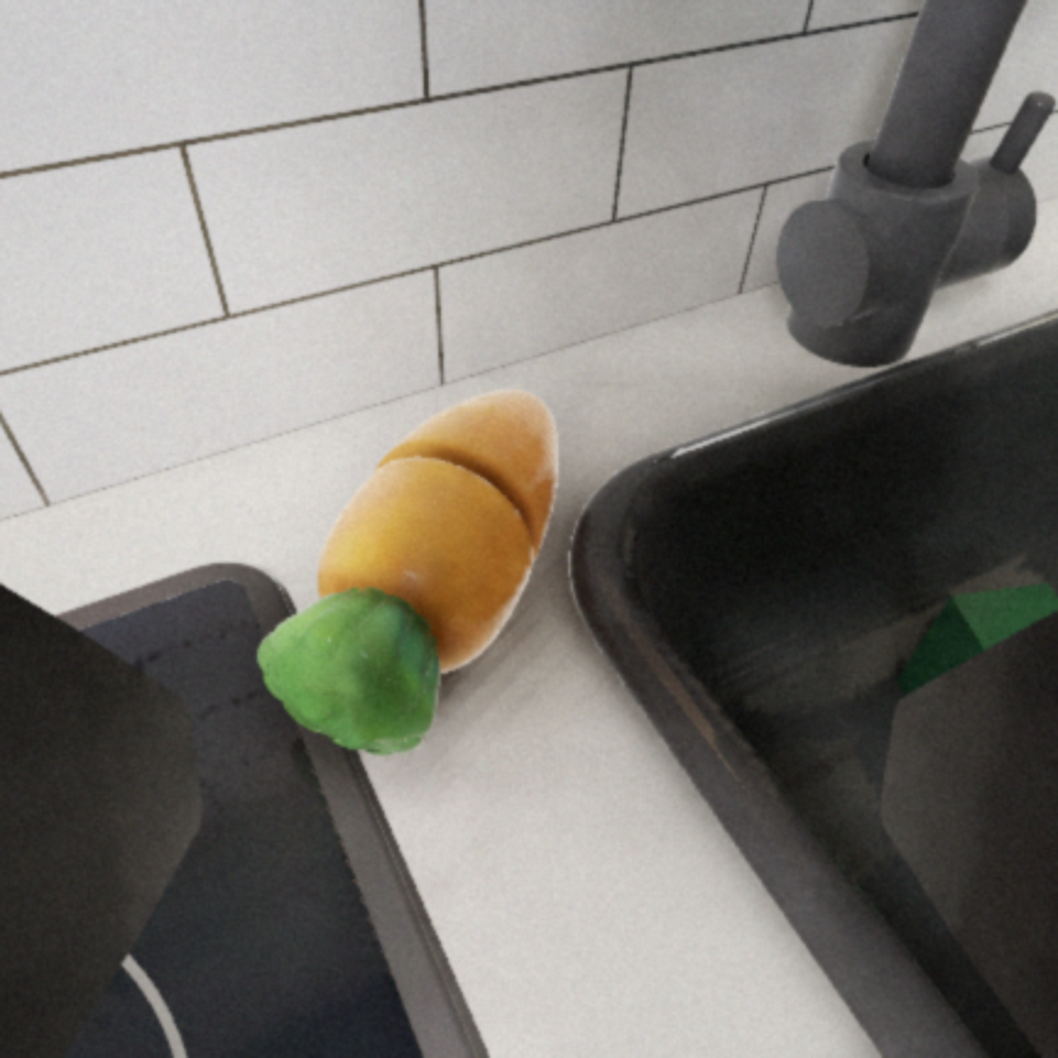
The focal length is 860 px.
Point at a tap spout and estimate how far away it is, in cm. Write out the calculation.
Location: (924, 157)
Edges: (899, 66), (983, 102)
Size in the image = sqrt((983 - 899)^2 + (102 - 66)^2) = 91 px
Real size: about 2.0 cm
Depth = focal length * real size / size in the image = 860 * 2.0 / 91 = 18.9 cm
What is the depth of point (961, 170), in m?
0.211
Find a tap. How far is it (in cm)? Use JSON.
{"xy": [1012, 182], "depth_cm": 22.4}
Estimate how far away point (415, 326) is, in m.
0.210
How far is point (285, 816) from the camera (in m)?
0.143
